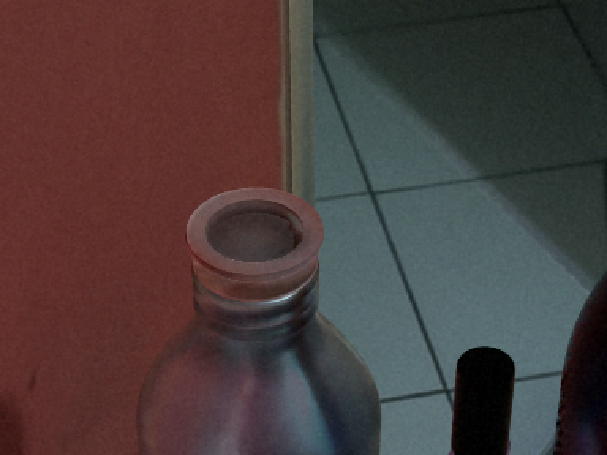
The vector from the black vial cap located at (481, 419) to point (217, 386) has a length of 0.11 m.
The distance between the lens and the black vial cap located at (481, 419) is 0.57 m.
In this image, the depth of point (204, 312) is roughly 0.49 m.
